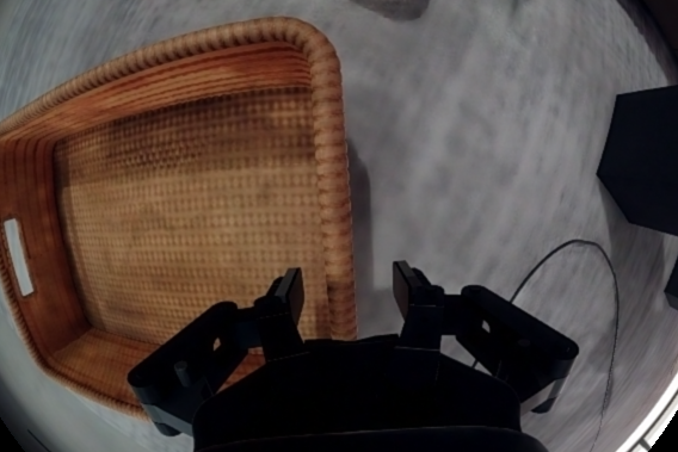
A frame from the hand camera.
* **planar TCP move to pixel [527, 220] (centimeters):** 20.3 right; 1.0 up
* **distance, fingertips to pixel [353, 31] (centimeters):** 22.2
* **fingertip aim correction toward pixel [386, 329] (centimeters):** 4.5 right; 10.8 down
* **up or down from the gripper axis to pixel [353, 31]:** up
